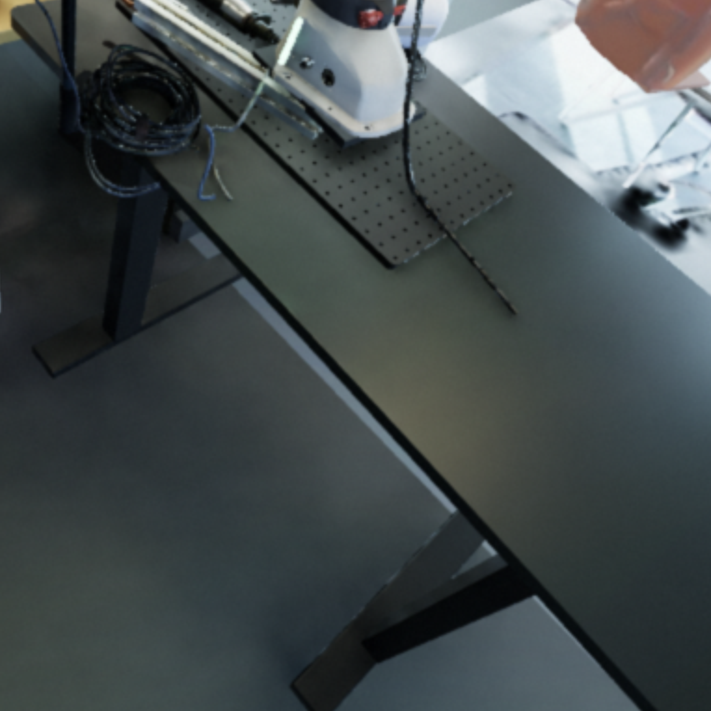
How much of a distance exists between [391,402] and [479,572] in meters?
0.474

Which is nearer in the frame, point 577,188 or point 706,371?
point 706,371

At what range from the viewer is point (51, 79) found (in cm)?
210.7

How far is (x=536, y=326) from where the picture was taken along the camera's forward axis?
92.5 centimetres

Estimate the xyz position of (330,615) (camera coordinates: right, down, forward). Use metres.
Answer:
(-0.062, 0.569, 1.542)

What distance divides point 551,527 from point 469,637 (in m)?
0.992

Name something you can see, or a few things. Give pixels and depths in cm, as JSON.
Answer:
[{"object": "black cable coil", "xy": [162, 140], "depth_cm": 83.6}]

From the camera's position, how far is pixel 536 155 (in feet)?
3.769

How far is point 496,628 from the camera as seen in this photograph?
167.7 centimetres

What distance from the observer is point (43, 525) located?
140.1cm

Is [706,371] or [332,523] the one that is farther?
[332,523]

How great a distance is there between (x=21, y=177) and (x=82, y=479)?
94.5 centimetres

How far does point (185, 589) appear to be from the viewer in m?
1.449

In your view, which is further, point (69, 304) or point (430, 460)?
point (69, 304)

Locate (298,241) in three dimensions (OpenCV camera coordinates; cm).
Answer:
(-7.4, -14.5, 85.6)

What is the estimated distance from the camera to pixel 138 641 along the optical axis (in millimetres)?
1362

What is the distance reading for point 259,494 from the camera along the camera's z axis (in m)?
1.626

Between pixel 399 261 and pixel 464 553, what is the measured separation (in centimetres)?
97.7
